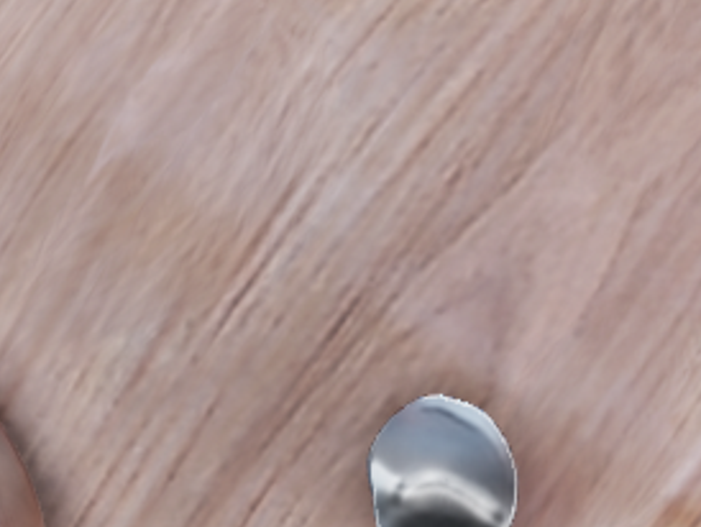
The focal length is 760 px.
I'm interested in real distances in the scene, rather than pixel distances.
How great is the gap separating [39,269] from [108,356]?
28 mm

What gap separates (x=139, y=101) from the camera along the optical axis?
0.562 feet

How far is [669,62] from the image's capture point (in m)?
0.156

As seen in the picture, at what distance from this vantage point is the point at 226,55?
0.169m

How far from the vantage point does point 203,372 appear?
16.7cm

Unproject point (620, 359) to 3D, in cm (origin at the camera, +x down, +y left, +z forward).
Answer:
(2.0, -5.8, 15.5)

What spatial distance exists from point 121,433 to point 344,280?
64 mm

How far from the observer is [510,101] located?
0.525 ft

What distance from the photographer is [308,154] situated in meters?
0.165

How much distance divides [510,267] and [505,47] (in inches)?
1.93

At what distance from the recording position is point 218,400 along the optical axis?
166 millimetres

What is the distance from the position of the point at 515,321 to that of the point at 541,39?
63mm

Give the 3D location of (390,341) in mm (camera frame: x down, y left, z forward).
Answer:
(17, -9, 162)

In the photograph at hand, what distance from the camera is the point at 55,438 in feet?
0.563

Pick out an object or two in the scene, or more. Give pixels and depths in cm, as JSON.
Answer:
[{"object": "spoon", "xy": [428, 451], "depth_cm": 15.6}]
